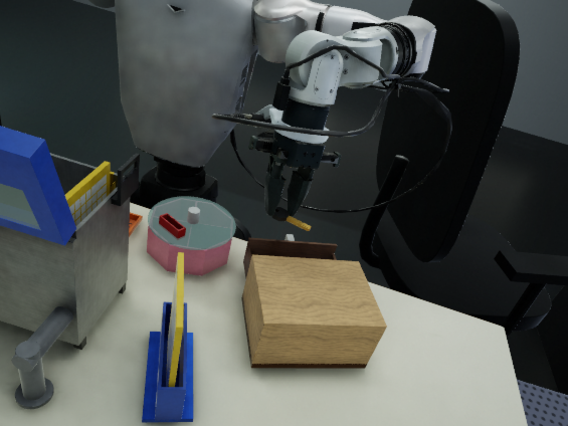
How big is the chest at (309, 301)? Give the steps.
Physical span ≈ 16.5 cm
Endpoints: (242, 301), (375, 301)
Apparent span = 375 - 242 = 133 px
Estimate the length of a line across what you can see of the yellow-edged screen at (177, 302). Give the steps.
Physical span ≈ 12.2 cm
Endpoints: (169, 386), (183, 256)
Apparent span = √((183 - 169)² + (386 - 256)²) = 131 px
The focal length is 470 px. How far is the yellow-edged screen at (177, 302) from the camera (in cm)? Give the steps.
Depth = focal length × physical span / apparent span = 470 × 12.2 / 131 = 43.8 cm
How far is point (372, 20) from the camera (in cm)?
61.7
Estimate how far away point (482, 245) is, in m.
1.41
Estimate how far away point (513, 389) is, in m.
0.60
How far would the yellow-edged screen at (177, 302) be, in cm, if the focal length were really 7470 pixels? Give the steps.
Depth = focal length × physical span / apparent span = 7470 × 12.2 / 131 = 695.7 cm
